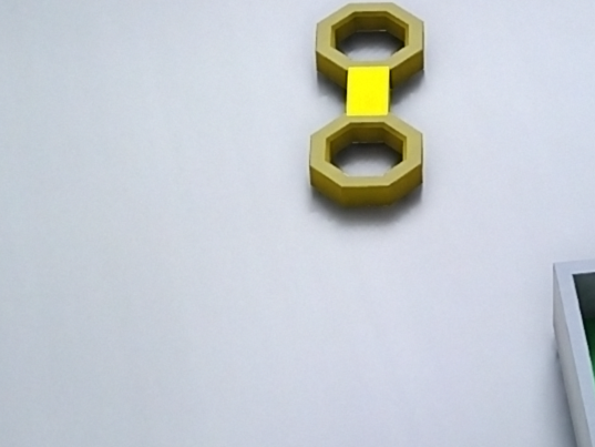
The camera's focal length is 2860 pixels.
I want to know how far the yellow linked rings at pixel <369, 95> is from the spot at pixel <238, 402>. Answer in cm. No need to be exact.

around 11 centimeters

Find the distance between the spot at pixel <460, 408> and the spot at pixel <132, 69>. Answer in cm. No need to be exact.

around 16 centimeters

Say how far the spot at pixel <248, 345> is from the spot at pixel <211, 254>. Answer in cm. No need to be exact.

around 3 centimeters

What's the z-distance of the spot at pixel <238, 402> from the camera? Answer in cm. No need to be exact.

around 68 centimeters

